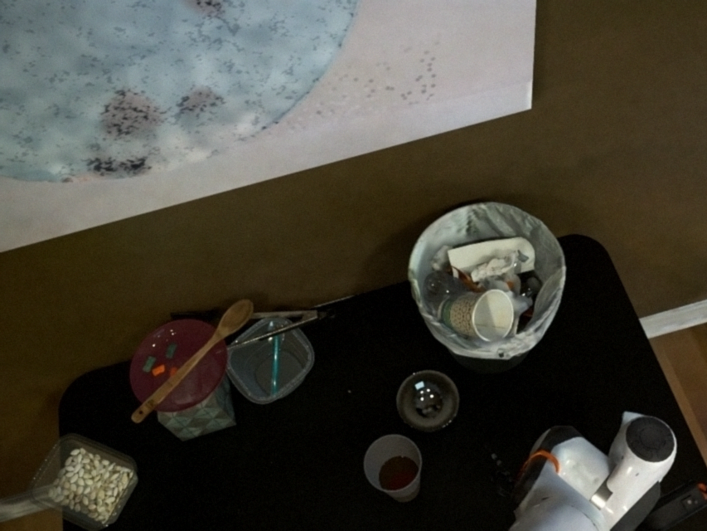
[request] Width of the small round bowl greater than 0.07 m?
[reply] yes
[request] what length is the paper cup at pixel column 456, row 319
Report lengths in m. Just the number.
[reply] 0.12
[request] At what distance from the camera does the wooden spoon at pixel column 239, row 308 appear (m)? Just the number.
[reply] 1.49
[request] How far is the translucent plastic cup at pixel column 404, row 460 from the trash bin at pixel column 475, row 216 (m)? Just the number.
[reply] 0.47
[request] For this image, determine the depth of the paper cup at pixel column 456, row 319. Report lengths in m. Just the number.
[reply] 1.29
